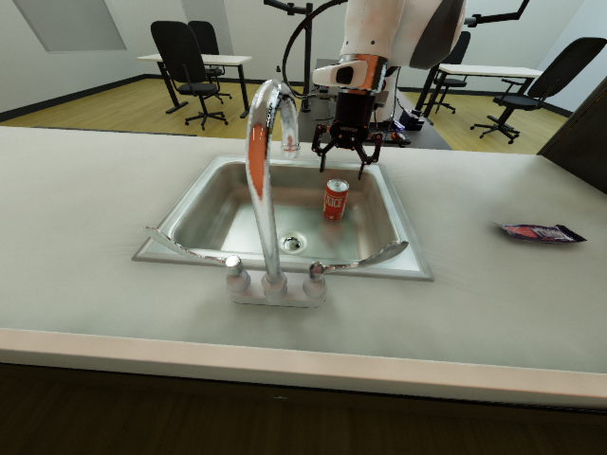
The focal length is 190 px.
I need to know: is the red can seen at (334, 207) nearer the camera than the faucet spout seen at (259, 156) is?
No.
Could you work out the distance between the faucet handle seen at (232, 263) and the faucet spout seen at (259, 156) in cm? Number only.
15.1
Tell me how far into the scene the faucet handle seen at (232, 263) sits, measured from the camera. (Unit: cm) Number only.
23.1
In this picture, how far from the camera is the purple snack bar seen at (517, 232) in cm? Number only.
35.0
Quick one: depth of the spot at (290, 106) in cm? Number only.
16.1
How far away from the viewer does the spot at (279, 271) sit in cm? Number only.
22.2
